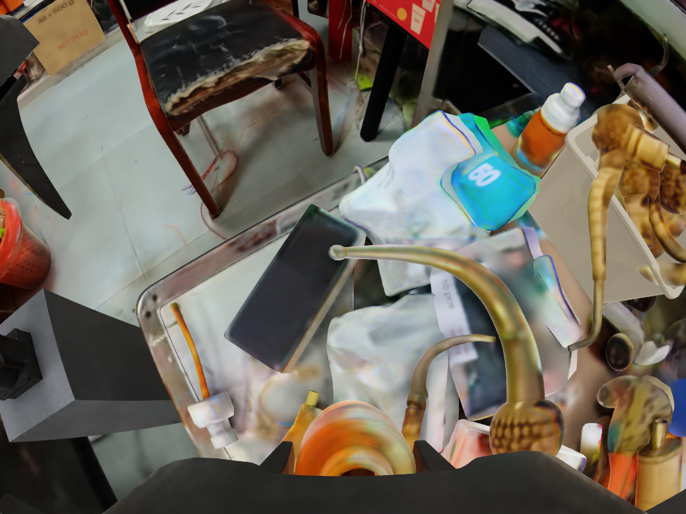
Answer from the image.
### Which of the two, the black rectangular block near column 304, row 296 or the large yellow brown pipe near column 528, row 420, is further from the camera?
black rectangular block

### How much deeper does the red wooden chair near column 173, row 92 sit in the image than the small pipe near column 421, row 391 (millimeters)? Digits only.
434

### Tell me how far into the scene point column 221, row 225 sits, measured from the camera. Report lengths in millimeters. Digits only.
1065

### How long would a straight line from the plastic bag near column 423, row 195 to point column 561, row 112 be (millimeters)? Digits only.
161

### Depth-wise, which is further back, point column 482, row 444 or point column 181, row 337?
point column 181, row 337

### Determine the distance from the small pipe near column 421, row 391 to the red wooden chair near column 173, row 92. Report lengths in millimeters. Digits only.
771

